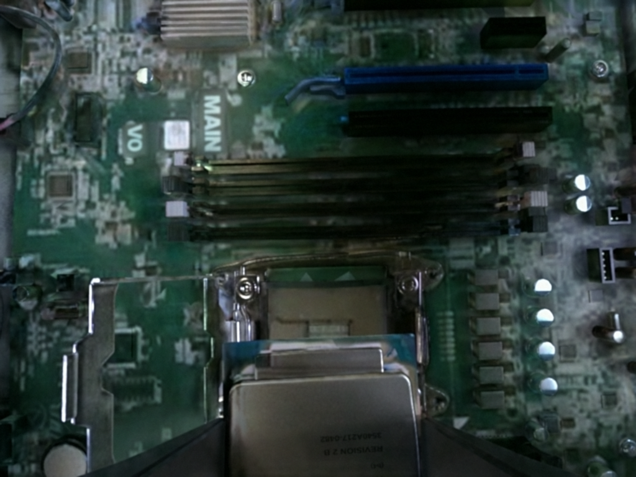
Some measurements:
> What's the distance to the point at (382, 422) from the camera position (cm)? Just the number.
8.6
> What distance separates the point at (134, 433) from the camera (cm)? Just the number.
17.2
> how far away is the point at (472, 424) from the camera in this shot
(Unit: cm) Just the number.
17.1
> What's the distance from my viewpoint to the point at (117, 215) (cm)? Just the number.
17.9
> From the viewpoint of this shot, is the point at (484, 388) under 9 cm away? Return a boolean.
false
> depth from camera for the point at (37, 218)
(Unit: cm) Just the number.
17.9
